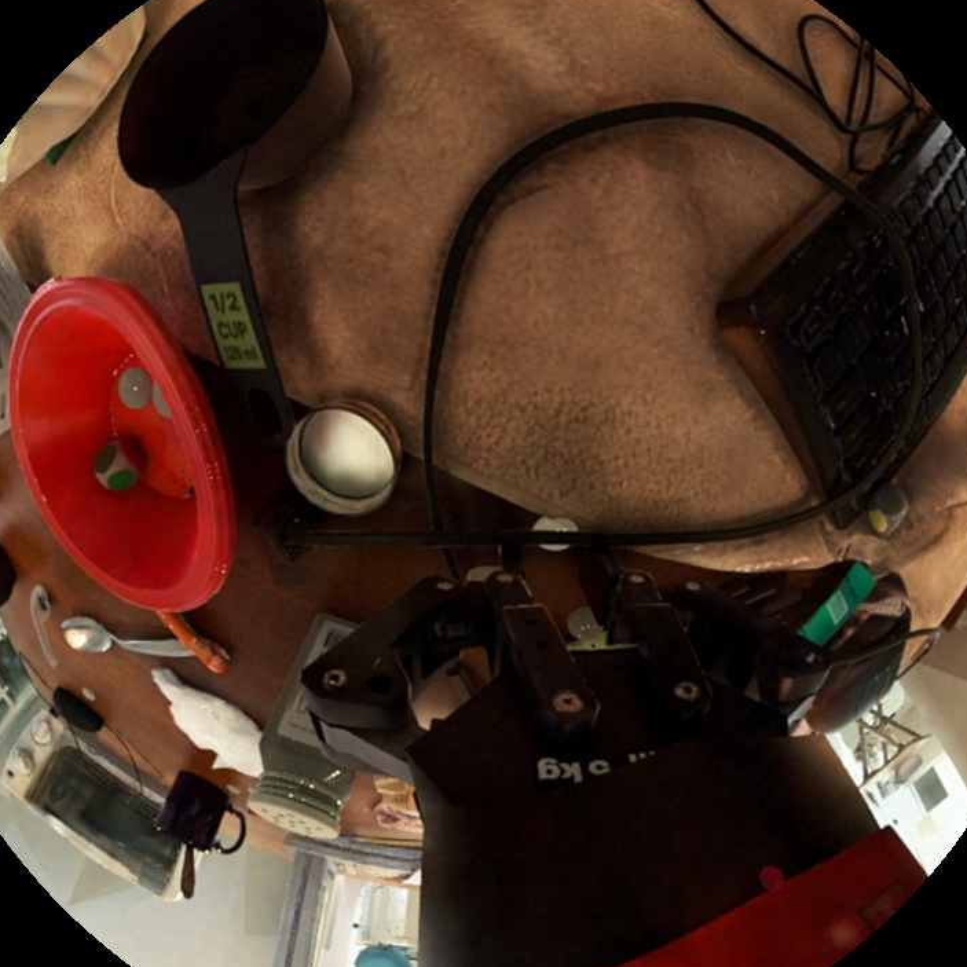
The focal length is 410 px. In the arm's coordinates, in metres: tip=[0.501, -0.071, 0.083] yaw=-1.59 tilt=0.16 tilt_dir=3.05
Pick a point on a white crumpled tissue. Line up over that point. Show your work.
White crumpled tissue: pixel (238, 736)
Going straight down, the gripper lands at: (546, 550)
Offset right in the image ≈ -0.207 m
Offset up in the image ≈ -0.187 m
Image right, in the arm's axes = (cos(yaw), sin(yaw)) = (cos(-1.59), sin(-1.59)) = (-0.019, -1.000)
Image up, in the arm's axes = (-sin(yaw), cos(yaw)) = (1.000, -0.019)
Move = offset right * image right + offset up * image up = -0.207 * (-0.019, -1.000) + (-0.187) * (1.000, -0.019) = (-0.183, 0.211) m
New position = tip + move = (0.501, -0.071) + (-0.183, 0.211) = (0.318, 0.140) m
Length of the move = sqrt((-0.183)^2 + 0.211^2) = 0.279 m
Lined up before the move (within 0.02 m)? 0.279 >= 0.02, so no
